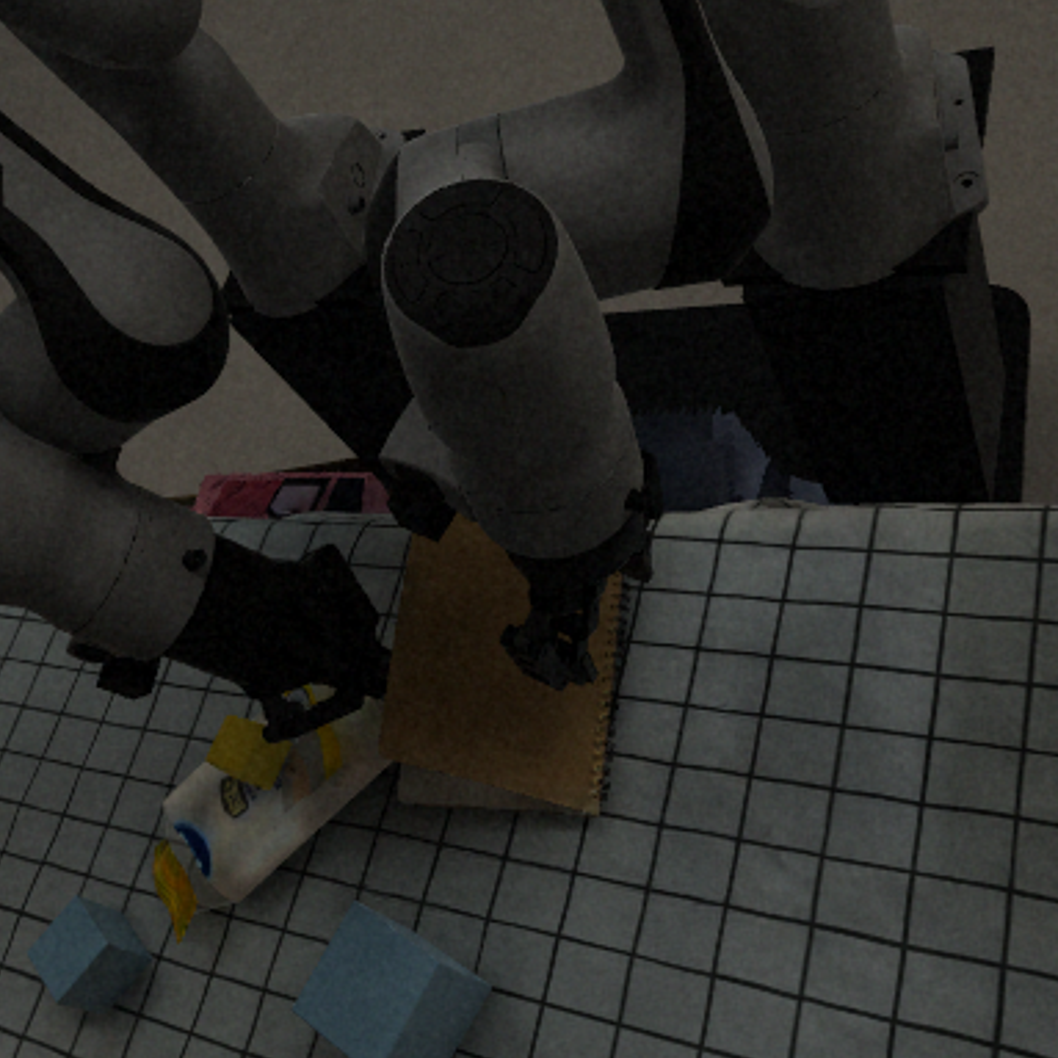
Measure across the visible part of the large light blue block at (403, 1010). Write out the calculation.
Real size ≈ 9.6 cm
Edges: (319, 961), (460, 1043)
Size in the image = sqrt((460 - 319)^2 + (1043 - 961)^2) = 163 px
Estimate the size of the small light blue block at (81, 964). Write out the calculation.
Real size ≈ 7.2 cm
Edges: (52, 999), (124, 915)
Size in the image = sqrt((124 - 52)^2 + (999 - 915)^2) = 111 px
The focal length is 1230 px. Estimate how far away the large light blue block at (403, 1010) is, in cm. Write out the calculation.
Distance from the camera = focal length * real size / size in the image = 1230 * 9.6 / 163 = 72.4 cm
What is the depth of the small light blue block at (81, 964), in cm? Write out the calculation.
Distance from the camera = focal length * real size / size in the image = 1230 * 7.2 / 111 = 79.8 cm
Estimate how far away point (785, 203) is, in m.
0.834
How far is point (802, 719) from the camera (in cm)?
73.1
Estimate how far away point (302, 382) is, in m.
1.242
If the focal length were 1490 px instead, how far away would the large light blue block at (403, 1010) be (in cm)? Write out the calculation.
Distance from the camera = focal length * real size / size in the image = 1490 * 9.6 / 163 = 87.8 cm
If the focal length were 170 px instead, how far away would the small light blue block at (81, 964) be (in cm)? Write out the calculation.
Distance from the camera = focal length * real size / size in the image = 170 * 7.2 / 111 = 11.0 cm
